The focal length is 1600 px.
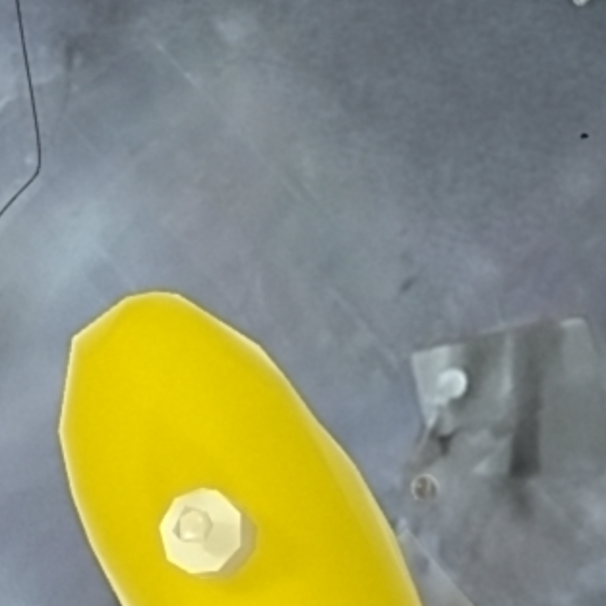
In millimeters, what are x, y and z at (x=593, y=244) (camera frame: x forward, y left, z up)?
(3429, -629, 125)

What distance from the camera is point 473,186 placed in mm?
3502

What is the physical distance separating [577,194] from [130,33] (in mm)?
1107

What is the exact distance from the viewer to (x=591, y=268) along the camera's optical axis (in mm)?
3417

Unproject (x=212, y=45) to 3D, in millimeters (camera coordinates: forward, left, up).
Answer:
(3681, 211, 596)

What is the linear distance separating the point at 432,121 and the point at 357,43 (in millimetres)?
261

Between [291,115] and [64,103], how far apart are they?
0.53m

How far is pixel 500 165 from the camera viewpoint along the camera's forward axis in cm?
350.6

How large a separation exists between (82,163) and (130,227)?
0.646 ft

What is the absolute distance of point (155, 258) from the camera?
3566mm

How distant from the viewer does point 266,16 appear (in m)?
3.68

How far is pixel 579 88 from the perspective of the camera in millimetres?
3525

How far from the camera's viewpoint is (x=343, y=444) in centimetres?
339.8

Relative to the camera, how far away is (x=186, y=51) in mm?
3686

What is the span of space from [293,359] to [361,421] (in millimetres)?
202

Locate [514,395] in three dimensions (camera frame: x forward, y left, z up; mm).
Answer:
(3371, -447, -196)

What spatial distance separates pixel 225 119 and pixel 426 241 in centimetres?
54.9

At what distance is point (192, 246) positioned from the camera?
3.56m
